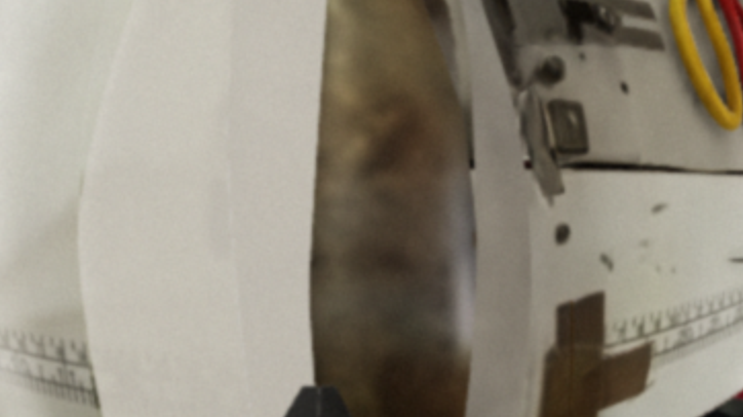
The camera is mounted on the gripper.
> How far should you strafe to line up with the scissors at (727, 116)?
17 cm to the right
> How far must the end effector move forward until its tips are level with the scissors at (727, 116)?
4 cm
